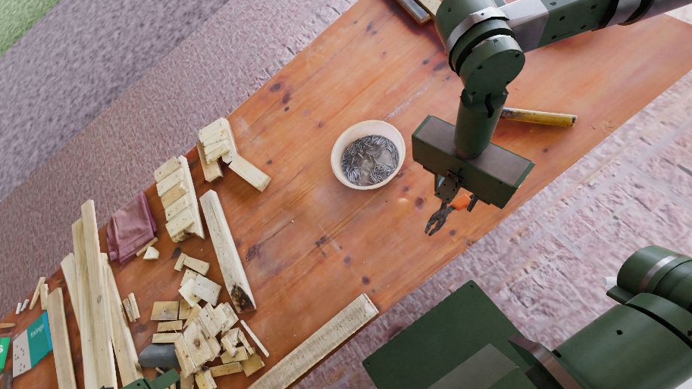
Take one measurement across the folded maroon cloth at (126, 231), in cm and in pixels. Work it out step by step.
Real span ≈ 17.6 cm
Edge pixels: (108, 247), (151, 211)
Apparent span = √((151 − 108)² + (247 − 211)²) = 56 px
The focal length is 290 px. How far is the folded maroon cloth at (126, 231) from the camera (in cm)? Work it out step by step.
Distance from the camera = focal length × real span / apparent span = 290 × 17.6 / 56 = 91.1 cm
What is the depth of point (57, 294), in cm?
90.8
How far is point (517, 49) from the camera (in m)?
0.241
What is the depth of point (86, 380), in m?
0.762
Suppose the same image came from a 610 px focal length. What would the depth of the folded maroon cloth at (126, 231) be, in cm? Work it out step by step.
Distance from the camera = focal length × real span / apparent span = 610 × 17.6 / 56 = 191.7 cm
